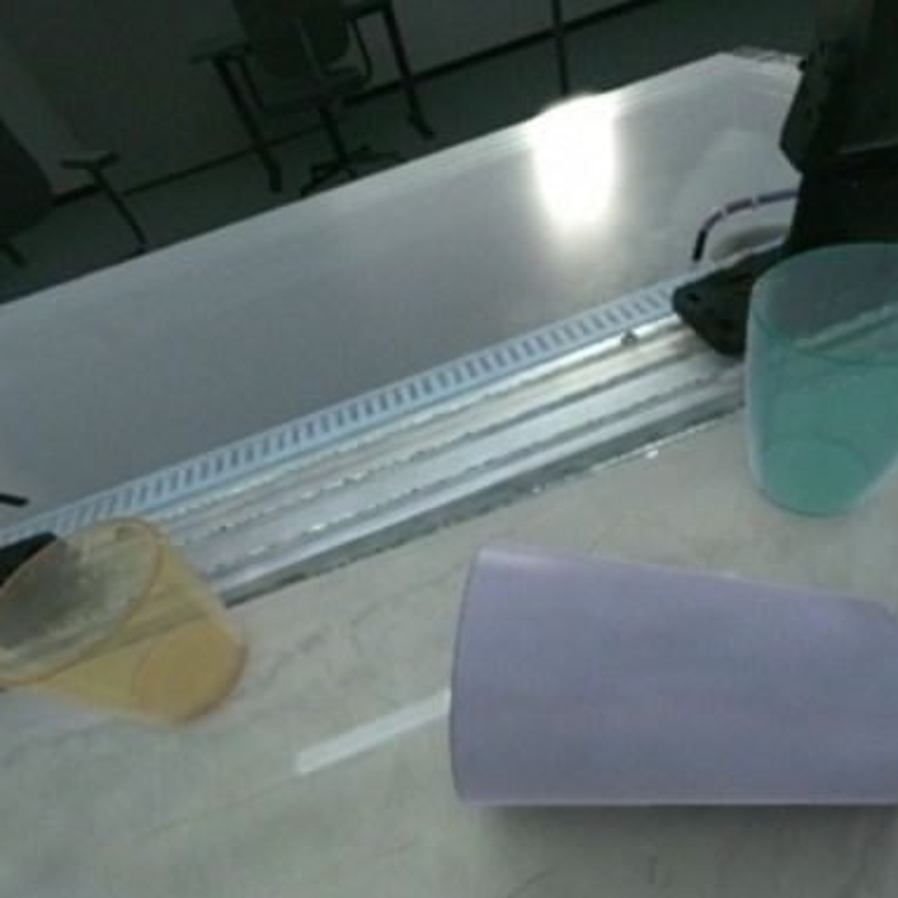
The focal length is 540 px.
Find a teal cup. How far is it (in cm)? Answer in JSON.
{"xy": [873, 346], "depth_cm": 23.8}
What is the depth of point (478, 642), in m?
0.152
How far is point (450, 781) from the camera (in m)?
0.210
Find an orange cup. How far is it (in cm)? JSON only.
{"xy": [130, 659], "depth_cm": 20.0}
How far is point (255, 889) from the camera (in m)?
0.200
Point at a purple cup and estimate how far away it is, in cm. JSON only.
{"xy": [795, 718], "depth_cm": 14.4}
